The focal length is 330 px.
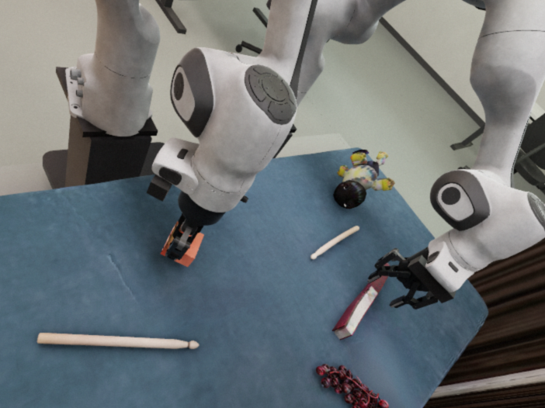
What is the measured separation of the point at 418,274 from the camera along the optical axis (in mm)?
647

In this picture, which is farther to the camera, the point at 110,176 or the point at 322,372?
the point at 110,176

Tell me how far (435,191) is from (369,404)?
1.421 feet

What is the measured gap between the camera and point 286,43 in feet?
1.471

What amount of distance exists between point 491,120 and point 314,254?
438 mm

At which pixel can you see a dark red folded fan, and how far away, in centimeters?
[357, 305], 76.8 centimeters

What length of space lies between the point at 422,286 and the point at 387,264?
0.233 m

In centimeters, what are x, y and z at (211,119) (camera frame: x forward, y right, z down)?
(38.8, -7.3, -9.8)

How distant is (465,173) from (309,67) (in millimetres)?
492

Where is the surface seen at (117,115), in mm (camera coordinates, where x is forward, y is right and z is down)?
(685, -332, -188)

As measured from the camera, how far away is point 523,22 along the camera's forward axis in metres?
0.559

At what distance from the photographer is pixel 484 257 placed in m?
0.616

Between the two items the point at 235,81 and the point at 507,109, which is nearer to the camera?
the point at 235,81

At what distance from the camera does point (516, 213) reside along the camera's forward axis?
1.881ft

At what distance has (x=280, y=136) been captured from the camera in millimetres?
375

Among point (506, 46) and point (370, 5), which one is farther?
point (370, 5)

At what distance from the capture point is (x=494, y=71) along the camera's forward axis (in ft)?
1.936

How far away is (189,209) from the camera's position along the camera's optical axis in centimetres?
46.6
